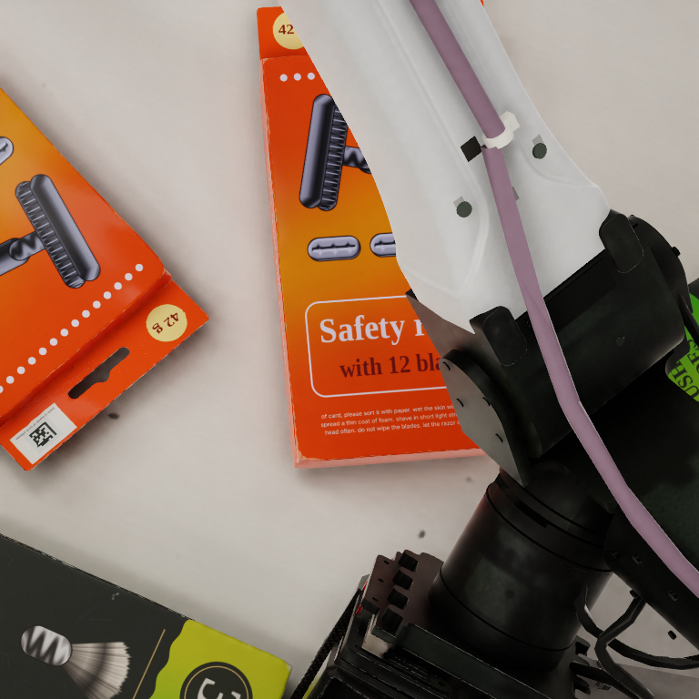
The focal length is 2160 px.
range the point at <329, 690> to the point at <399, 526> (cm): 11.9
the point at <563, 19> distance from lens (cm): 96.9
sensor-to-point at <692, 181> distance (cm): 96.0
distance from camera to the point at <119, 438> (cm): 91.2
